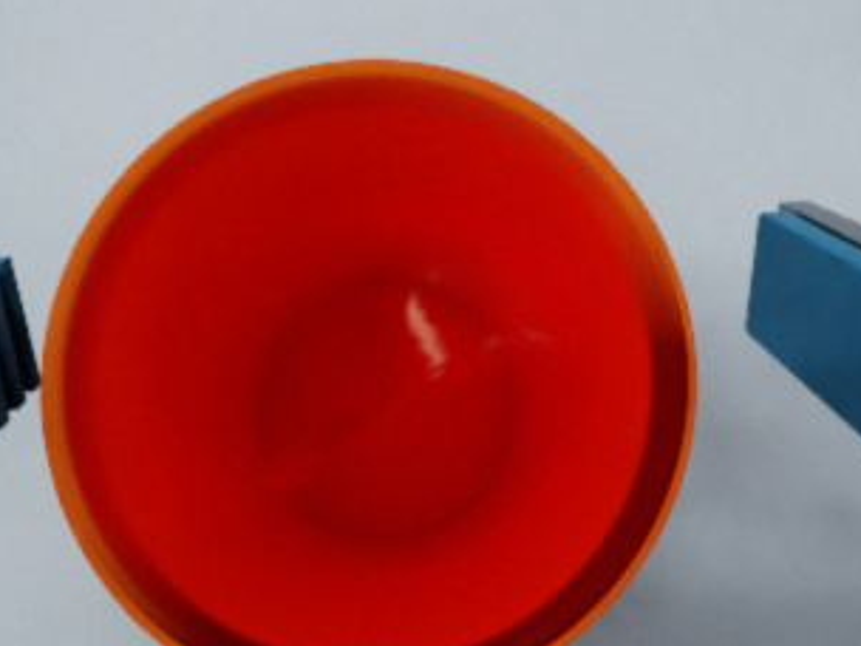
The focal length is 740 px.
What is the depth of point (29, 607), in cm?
14.0
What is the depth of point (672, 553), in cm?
14.6
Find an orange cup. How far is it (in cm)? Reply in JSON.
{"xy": [375, 262], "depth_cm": 14.2}
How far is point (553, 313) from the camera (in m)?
0.12
